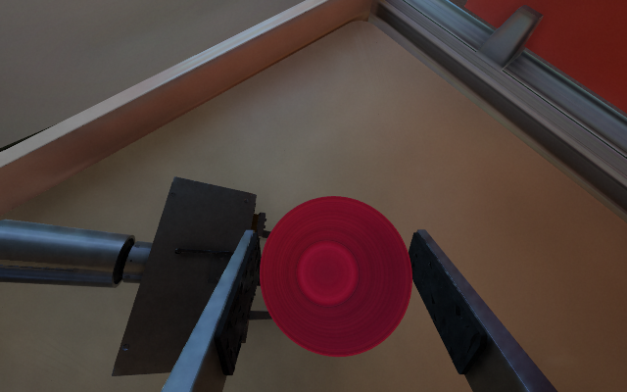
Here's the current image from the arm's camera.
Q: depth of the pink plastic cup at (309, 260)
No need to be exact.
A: 19 centimetres.
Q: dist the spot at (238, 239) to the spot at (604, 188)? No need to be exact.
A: 57 centimetres.
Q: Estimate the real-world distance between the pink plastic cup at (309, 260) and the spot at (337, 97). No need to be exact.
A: 35 centimetres.
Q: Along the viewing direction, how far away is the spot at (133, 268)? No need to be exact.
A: 20 centimetres.
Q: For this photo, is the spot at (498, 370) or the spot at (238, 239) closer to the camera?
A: The spot at (498, 370).
